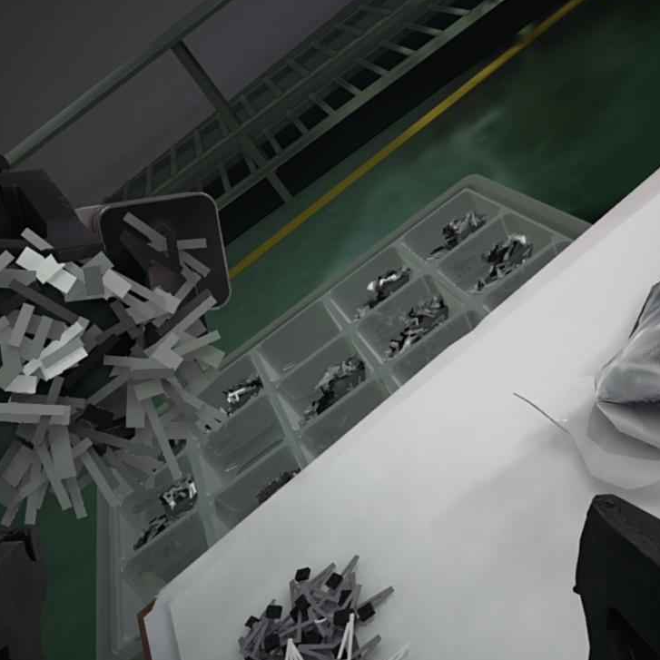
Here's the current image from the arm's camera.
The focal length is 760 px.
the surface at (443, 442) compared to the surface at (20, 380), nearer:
The surface at (20, 380)
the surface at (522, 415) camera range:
353 millimeters
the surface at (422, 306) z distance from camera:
798 millimeters
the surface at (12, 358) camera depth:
158 millimeters
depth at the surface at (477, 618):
288 millimeters
